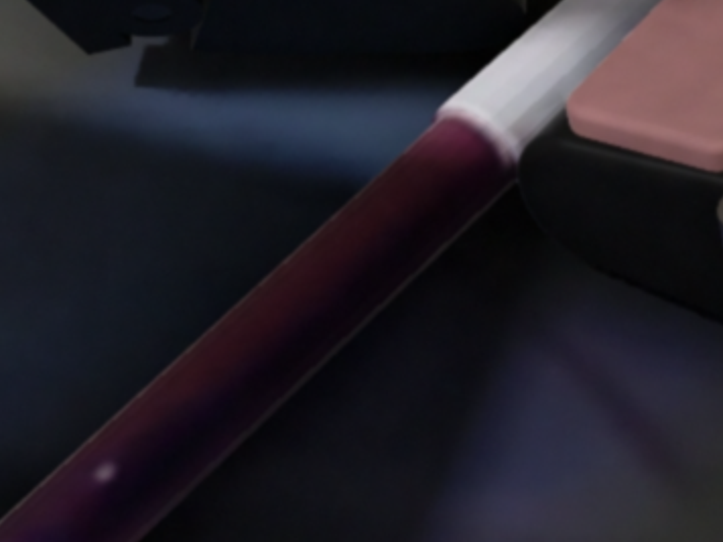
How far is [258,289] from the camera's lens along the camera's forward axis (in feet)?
1.593

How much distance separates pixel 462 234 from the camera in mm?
507

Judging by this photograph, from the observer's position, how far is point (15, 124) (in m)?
0.521

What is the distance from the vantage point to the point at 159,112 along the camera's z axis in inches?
20.53

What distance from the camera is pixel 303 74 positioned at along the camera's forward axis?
0.525 m

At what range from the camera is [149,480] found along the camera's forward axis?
1.539 ft

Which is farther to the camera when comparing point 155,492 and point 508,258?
point 508,258

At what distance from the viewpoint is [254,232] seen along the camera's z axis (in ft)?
1.667

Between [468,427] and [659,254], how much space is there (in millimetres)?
25

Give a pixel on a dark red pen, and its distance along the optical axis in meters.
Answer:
(214, 386), 0.476 meters

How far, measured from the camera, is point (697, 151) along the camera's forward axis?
0.482 m

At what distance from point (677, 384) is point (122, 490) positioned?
0.058 m

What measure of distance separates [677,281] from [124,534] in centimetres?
6.3

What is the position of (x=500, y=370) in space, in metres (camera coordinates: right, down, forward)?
(0.013, 0.010, 0.493)

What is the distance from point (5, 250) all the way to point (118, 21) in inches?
1.02

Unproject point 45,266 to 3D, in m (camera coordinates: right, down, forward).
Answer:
(-0.031, 0.000, 0.505)
